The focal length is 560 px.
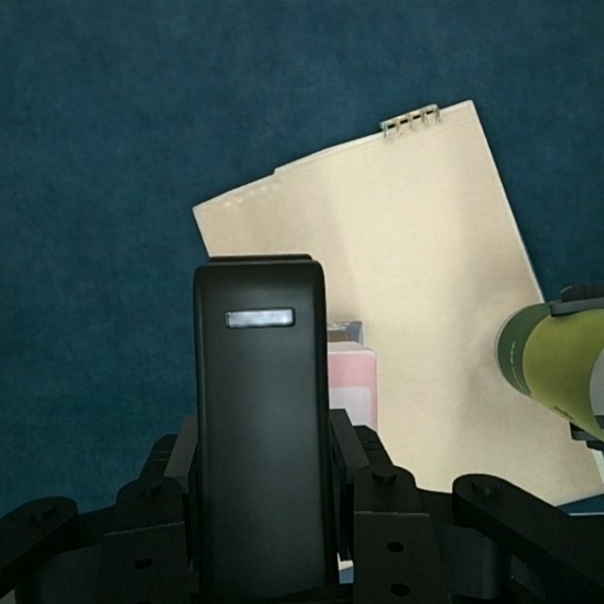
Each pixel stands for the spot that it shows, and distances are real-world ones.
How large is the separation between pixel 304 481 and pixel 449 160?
13.32 inches

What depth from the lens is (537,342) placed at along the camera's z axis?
294mm

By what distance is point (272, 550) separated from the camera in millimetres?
106

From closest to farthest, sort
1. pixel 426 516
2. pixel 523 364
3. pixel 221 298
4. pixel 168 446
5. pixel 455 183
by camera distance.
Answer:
pixel 426 516 → pixel 221 298 → pixel 168 446 → pixel 523 364 → pixel 455 183

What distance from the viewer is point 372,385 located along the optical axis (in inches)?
7.21

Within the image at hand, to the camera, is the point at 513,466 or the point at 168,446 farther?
the point at 513,466

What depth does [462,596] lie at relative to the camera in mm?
105

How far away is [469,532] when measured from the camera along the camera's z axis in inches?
4.02

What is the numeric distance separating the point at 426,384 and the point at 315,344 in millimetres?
317

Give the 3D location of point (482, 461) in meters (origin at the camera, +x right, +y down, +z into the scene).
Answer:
(0.133, 0.118, 0.410)

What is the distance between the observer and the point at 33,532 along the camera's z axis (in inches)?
3.71

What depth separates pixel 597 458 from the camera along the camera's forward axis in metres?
0.40

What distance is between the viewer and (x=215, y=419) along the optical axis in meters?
0.11

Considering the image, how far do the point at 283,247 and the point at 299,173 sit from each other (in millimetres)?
55

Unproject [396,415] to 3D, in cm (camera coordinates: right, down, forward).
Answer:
(7.0, 8.4, 41.2)

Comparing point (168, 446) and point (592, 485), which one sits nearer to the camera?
point (168, 446)

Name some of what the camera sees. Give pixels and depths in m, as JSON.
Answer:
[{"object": "black stapler", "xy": [250, 515], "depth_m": 0.106}]

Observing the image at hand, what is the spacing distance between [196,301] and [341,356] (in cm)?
8.0
